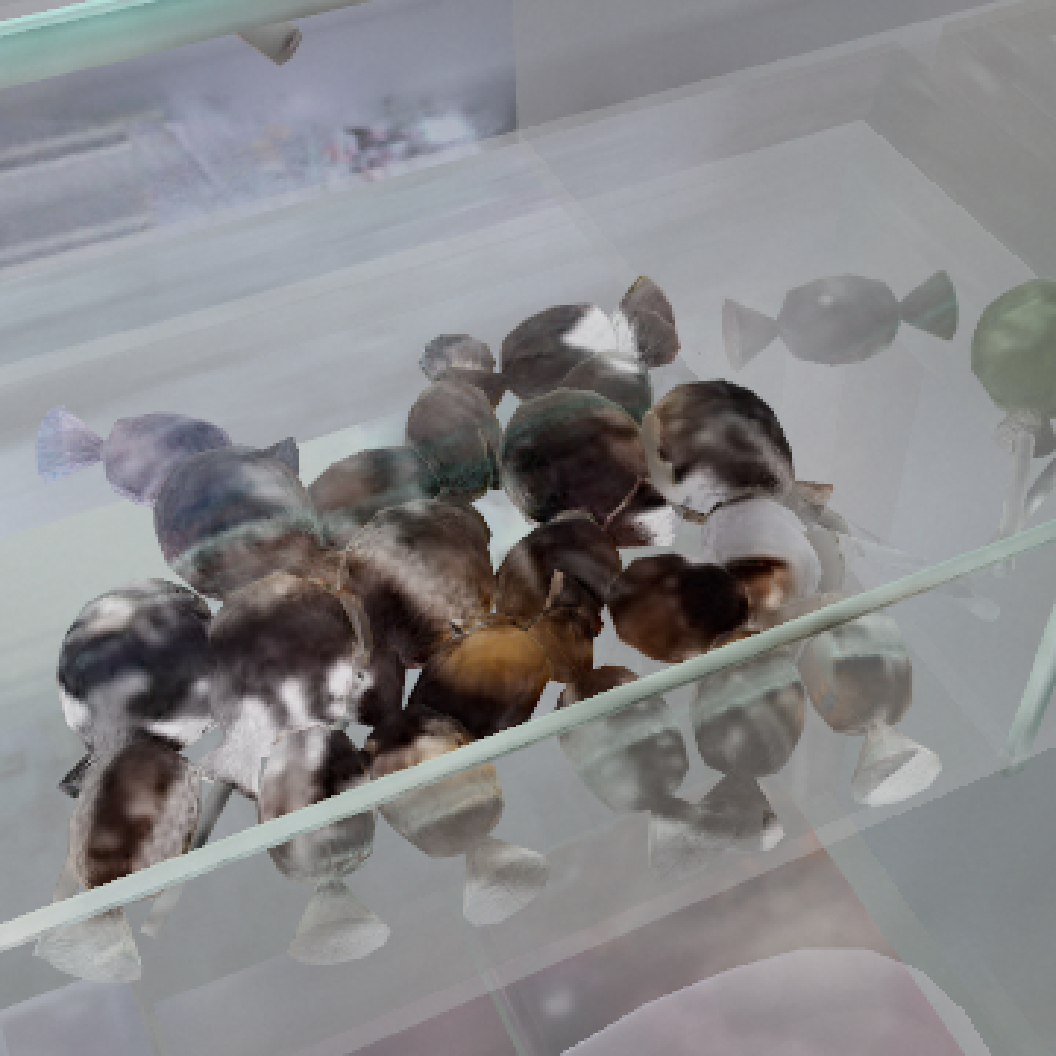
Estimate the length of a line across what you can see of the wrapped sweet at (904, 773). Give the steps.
Actual size ~ 1.0 cm
Edge pixels: (871, 784), (938, 762)
Size in the image = sqrt((938 - 871)**2 + (784 - 762)**2) = 71 px
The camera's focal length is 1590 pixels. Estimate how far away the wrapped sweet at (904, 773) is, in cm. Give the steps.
Depth = focal length * actual size / size in the image = 1590 * 1.0 / 71 = 22.4 cm
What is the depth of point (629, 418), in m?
0.263
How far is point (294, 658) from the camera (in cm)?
22.6
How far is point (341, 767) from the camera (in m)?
0.222
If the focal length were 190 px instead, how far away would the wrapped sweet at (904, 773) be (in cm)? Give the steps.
Depth = focal length * actual size / size in the image = 190 * 1.0 / 71 = 2.7 cm
